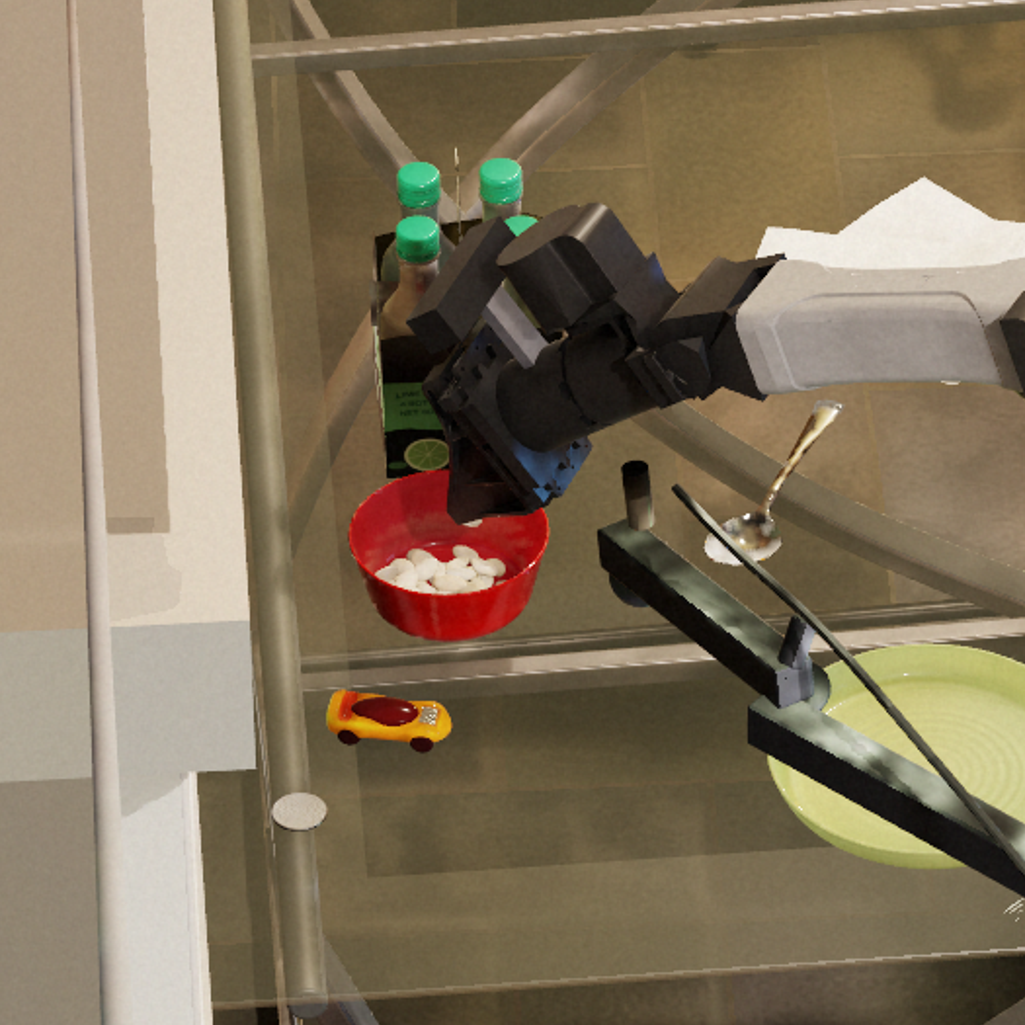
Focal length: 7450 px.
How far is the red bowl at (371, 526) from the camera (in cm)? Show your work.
Actual size ≈ 11.6 cm
Edges: (351, 520), (531, 594)
Size in pixels = sqrt((531 - 351)^2 + (594 - 520)^2) = 195 px
Distance = focal length * actual size / size in pixels = 7450 * 11.6 / 195 = 443.2 cm
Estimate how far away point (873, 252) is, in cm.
466.0
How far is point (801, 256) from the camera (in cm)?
465.8
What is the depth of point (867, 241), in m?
4.670
